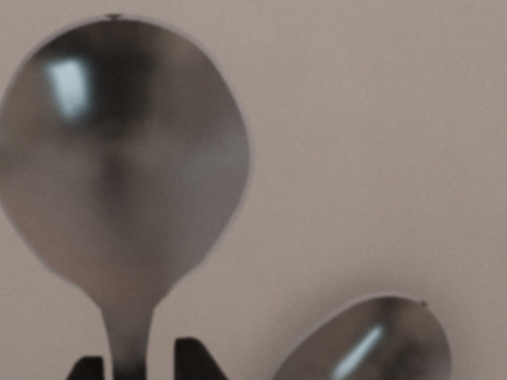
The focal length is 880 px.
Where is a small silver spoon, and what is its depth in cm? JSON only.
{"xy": [87, 119], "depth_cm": 11.1}
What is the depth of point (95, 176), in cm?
11.2
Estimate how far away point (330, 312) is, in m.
0.196
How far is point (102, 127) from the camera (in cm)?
11.2
